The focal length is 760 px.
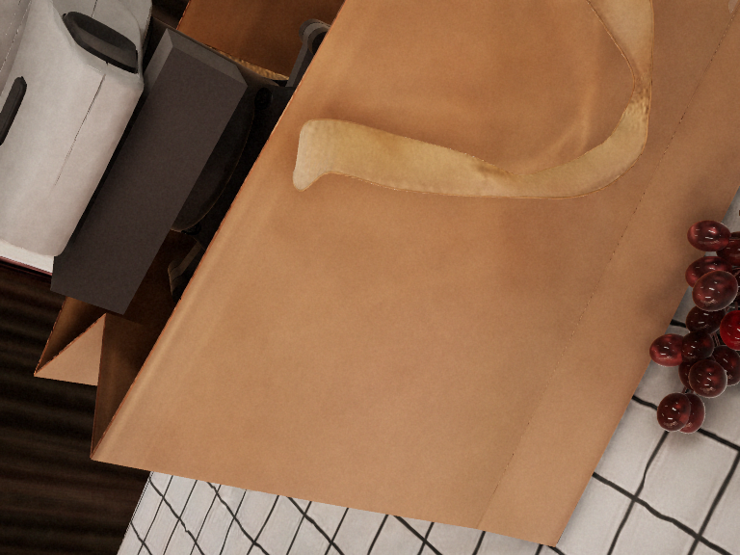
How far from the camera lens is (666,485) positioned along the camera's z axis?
39.5 centimetres

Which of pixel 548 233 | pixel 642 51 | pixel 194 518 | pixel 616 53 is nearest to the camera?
pixel 642 51

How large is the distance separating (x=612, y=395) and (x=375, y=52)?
0.24 m

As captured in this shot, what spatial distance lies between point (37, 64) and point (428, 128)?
5.53 inches

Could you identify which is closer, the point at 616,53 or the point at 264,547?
the point at 616,53

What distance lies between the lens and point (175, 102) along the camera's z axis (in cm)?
23.2

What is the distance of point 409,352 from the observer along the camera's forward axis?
34.5cm

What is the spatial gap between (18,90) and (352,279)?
141mm

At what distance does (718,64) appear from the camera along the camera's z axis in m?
0.39

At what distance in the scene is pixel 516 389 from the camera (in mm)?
385

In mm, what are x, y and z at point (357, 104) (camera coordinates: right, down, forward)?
(-4, -62, 274)

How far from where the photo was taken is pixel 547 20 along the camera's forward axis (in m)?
0.30

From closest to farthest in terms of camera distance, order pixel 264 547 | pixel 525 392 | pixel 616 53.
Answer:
1. pixel 616 53
2. pixel 525 392
3. pixel 264 547

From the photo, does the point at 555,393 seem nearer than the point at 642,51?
No

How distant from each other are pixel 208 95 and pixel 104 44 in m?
0.04

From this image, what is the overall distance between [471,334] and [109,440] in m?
0.17

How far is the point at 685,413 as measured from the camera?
1.227 feet

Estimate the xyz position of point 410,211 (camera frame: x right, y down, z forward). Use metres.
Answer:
(0.017, -0.027, 0.314)

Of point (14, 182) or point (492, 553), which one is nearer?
point (14, 182)

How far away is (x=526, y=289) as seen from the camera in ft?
1.21

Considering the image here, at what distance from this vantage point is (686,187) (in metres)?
0.40

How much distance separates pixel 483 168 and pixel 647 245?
0.544 ft

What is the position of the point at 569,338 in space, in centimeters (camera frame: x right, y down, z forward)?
(10.3, 3.2, 39.2)
